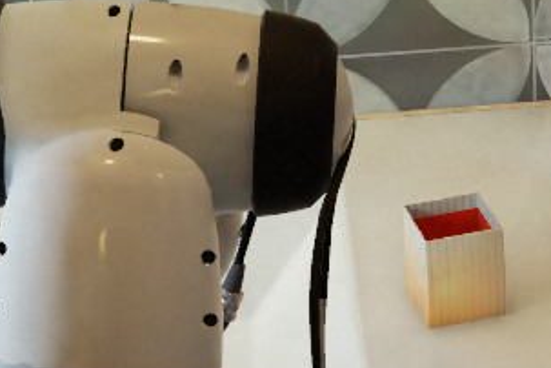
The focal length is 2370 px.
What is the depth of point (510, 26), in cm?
217.0
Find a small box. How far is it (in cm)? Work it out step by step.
Location: (459, 274)
Edges: (451, 196), (458, 324)
Span in pixels = sqrt((458 - 451)**2 + (324 - 196)**2) = 128 px
Actual span ~ 10.2 cm
Distance = focal length * actual span / span in pixels = 2370 * 10.2 / 128 = 188.9 cm
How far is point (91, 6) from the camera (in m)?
1.16
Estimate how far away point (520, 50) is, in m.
2.18
